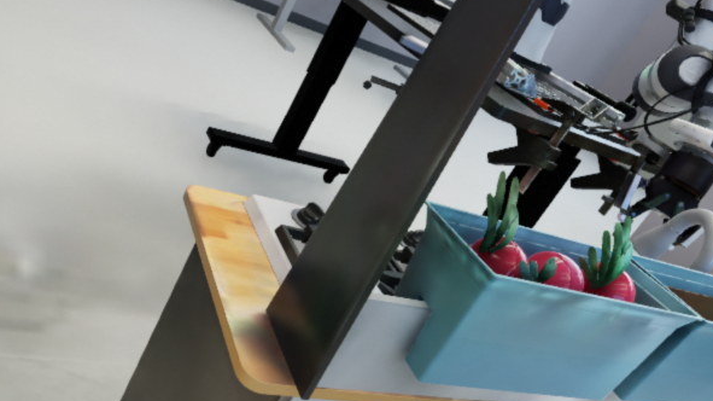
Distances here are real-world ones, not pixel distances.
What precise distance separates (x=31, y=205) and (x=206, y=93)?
4.341ft

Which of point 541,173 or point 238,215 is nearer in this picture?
point 238,215

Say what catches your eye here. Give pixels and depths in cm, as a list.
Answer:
- tap (643, 245): 90.0 cm
- toy radish (617, 284): 61.7 cm
- teal planter box (502, 319): 51.7 cm

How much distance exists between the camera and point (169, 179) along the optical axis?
1881mm

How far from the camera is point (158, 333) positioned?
2.535 ft

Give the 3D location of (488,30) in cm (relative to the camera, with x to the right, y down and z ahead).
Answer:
(8.4, -11.1, 42.5)

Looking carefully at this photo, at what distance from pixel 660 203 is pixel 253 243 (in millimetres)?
725

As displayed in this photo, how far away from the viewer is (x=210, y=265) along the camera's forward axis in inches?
23.59

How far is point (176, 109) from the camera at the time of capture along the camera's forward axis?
2.36 metres

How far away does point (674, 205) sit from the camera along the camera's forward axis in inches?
43.26

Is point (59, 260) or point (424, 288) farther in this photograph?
point (59, 260)

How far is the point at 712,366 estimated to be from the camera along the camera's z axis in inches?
27.70

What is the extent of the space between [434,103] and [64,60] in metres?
2.16

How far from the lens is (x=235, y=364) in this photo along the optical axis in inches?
20.27

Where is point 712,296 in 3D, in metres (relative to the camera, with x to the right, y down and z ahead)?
(0.401, 0.107, 0.798)

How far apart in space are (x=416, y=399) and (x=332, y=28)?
5.459 ft

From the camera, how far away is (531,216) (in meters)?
1.45
